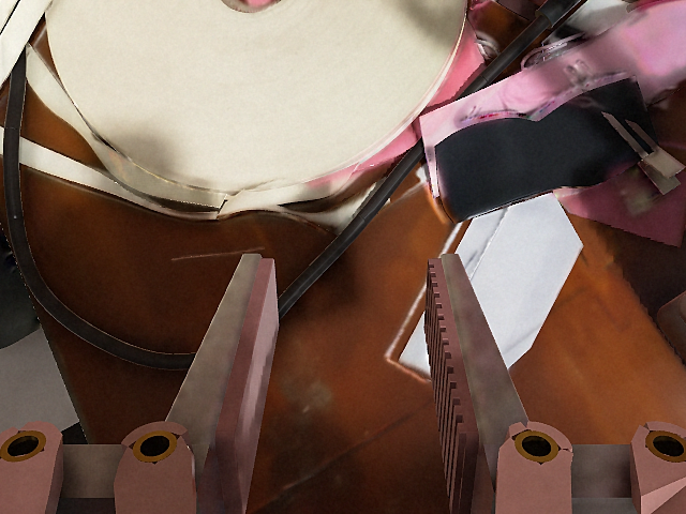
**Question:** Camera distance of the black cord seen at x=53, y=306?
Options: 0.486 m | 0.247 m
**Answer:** 0.247 m

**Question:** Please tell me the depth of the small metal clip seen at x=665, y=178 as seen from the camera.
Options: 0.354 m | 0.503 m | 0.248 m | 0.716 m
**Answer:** 0.248 m

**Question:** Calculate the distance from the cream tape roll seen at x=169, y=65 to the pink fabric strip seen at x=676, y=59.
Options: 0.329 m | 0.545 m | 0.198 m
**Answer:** 0.198 m

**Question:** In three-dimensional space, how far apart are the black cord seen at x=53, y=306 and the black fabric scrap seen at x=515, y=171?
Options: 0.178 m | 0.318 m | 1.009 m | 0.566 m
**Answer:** 0.178 m

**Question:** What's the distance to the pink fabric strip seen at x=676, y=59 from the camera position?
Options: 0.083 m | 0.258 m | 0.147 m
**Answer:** 0.258 m

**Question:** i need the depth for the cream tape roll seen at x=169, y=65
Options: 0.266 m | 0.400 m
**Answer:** 0.266 m

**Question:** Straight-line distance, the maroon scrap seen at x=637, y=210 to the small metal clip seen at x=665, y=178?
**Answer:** 0.016 m

